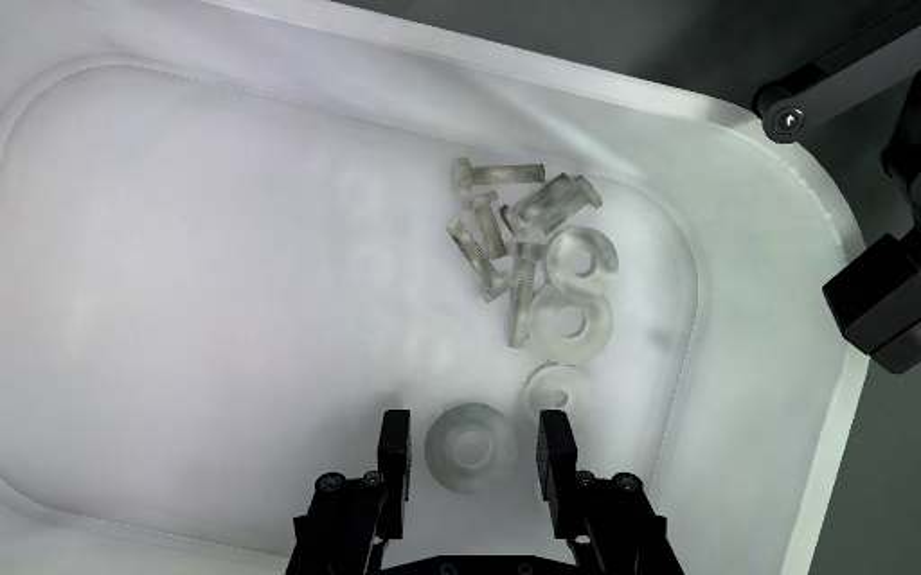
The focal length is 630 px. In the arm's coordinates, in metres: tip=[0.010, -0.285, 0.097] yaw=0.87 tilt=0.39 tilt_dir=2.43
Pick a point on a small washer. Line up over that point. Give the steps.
Small washer: at (565, 381)
Where the gripper would land: (472, 426)
Gap right in the picture ≈ 0.028 m
Gap up in the picture ≈ 0.013 m
Picture right, in the arm's axes = (cos(yaw), sin(yaw)) = (cos(0.87), sin(0.87)) = (0.645, 0.764)
Picture up, in the arm's axes = (-sin(yaw), cos(yaw)) = (-0.764, 0.645)
Move = gap right * picture right + gap up * picture up = 0.028 * (0.645, 0.764) + 0.013 * (-0.764, 0.645) = (0.008, 0.030) m
New position = tip + move = (0.010, -0.285) + (0.008, 0.030) = (0.018, -0.255) m
Length of the move = sqrt(0.008^2 + 0.030^2) = 0.031 m
Lined up before moving (within 0.02 m)? 0.031 >= 0.02, so no
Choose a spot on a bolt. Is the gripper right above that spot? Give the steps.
Bolt: at (522, 176)
Where the gripper would land: (472, 426)
Gap right in the picture ≈ 0.014 m
Gap up in the picture ≈ 0.075 m
Picture right, in the arm's axes = (cos(yaw), sin(yaw)) = (cos(0.87), sin(0.87)) = (0.645, 0.764)
Picture up, in the arm's axes = (-sin(yaw), cos(yaw)) = (-0.764, 0.645)
Move = gap right * picture right + gap up * picture up = 0.014 * (0.645, 0.764) + 0.075 * (-0.764, 0.645) = (-0.048, 0.059) m
New position = tip + move = (0.010, -0.285) + (-0.048, 0.059) = (-0.038, -0.226) m
Length of the move = sqrt((-0.048)^2 + 0.059^2) = 0.076 m
Lined up (within 0.02 m)? 0.076 >= 0.02, so no
